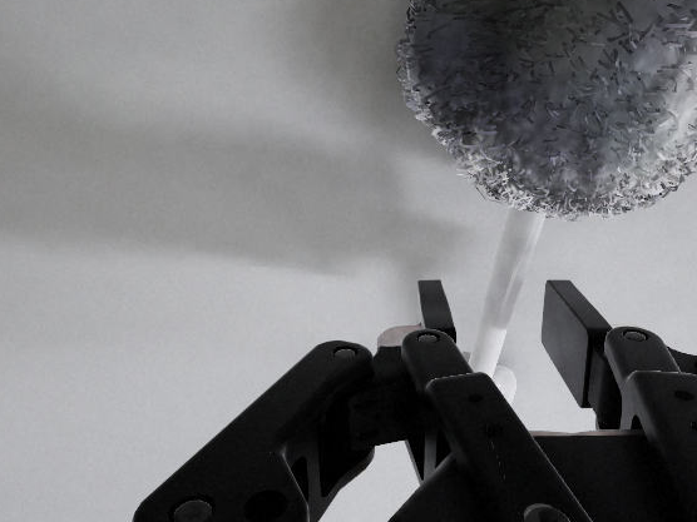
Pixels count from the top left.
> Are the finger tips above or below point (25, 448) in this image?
above
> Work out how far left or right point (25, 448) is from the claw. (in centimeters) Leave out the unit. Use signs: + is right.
-19.8
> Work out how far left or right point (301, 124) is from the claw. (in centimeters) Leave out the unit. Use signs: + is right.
-5.7
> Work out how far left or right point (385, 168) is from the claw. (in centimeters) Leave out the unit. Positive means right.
-3.3
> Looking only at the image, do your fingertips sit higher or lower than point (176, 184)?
lower
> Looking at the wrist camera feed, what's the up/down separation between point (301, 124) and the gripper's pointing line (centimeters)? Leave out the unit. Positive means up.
+5.5
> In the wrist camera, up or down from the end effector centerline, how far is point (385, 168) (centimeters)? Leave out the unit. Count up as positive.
+4.1
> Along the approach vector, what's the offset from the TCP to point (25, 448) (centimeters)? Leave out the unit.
5.8
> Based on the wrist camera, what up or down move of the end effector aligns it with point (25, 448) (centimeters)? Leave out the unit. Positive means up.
-9.6
